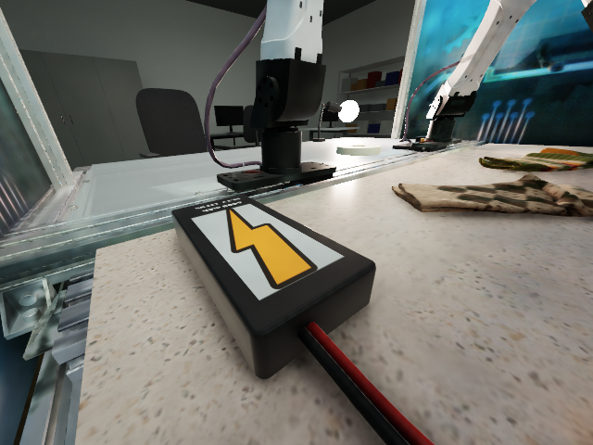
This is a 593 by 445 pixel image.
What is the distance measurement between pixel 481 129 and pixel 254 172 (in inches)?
38.37

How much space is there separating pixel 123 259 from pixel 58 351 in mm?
64

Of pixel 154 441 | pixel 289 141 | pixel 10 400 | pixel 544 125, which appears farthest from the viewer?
pixel 544 125

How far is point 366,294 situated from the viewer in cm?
11.3

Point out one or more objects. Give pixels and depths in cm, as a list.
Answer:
- green striped sock [486,163]: 44.9 cm
- black battery pack [389,432]: 6.2 cm
- tape roll [376,148]: 60.6 cm
- argyle sock [527,196]: 25.9 cm

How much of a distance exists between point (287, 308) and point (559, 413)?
0.318ft

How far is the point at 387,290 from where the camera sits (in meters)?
0.134

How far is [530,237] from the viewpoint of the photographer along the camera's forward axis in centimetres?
19.7

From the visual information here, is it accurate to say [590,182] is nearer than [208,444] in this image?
No

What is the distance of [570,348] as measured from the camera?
0.349 ft

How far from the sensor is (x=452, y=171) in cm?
42.2

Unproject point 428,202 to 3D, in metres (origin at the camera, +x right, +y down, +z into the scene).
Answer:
(0.132, -0.021, 0.238)

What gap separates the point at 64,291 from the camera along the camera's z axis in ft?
0.485

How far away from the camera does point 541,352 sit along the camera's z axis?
0.103 meters

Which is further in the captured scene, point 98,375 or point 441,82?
point 441,82

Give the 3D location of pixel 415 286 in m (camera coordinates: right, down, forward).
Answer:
(0.069, 0.038, 0.138)

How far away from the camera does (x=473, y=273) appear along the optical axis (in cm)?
15.2

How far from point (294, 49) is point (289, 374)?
0.966 ft
